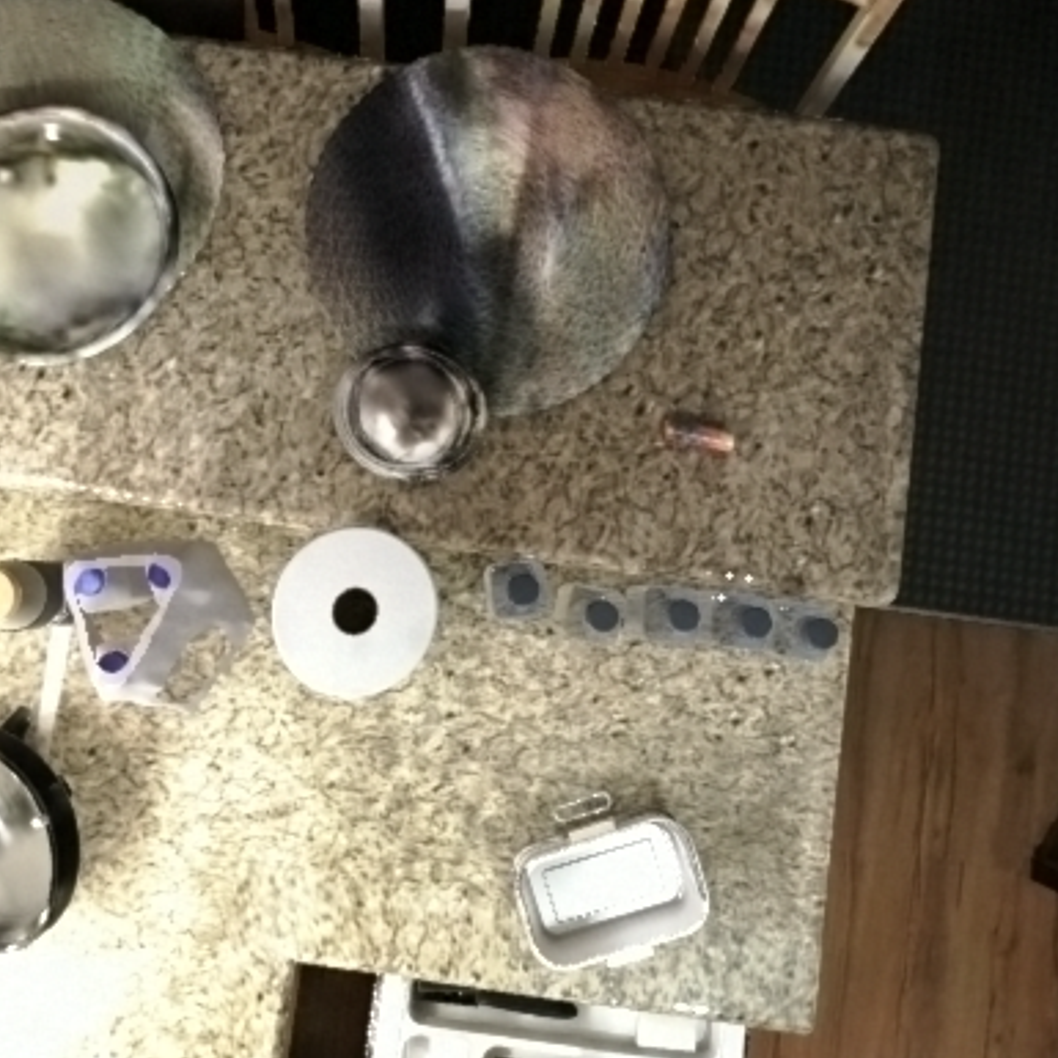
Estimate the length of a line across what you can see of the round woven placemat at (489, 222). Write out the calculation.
Physical span ≈ 38.3 cm
Edge pixels: (320, 153), (660, 293)
Apparent span = √((660 - 320)² + (293 - 153)²) = 368 px
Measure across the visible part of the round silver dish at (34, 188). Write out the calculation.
Physical span ≈ 27.0 cm
Edge pixels: (43, 104), (43, 365)
Apparent span = 365 - 104 = 261 px
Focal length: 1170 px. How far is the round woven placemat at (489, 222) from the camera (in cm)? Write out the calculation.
Distance = focal length · physical span / apparent span = 1170 · 38.3 / 368 = 121.8 cm
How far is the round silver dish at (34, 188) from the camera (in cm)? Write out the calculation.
Distance = focal length · physical span / apparent span = 1170 · 27.0 / 261 = 121.0 cm
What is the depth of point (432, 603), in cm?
102.3
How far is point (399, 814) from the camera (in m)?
1.281
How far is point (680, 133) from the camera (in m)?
1.237
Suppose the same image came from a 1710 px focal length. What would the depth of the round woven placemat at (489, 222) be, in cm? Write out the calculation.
Distance = focal length · physical span / apparent span = 1710 · 38.3 / 368 = 178.0 cm
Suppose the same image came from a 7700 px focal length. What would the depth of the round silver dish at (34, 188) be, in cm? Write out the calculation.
Distance = focal length · physical span / apparent span = 7700 · 27.0 / 261 = 796.6 cm
